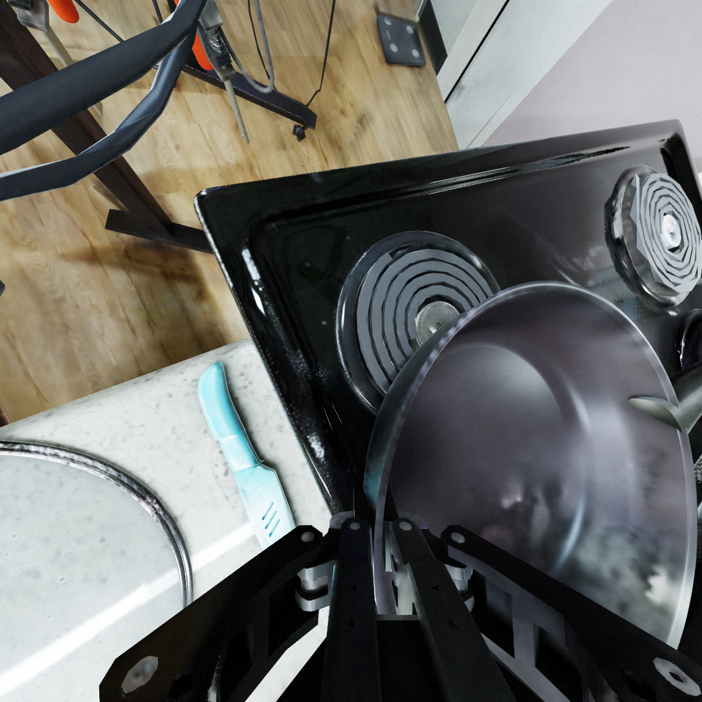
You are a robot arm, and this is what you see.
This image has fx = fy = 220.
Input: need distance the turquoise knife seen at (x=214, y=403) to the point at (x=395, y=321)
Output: 6.3 inches
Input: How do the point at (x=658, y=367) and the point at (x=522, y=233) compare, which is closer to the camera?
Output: the point at (x=658, y=367)
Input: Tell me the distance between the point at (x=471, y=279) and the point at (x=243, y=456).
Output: 10.1 inches
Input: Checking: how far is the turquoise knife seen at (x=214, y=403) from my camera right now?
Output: 7.0 inches
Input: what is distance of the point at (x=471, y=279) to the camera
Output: 8.2 inches
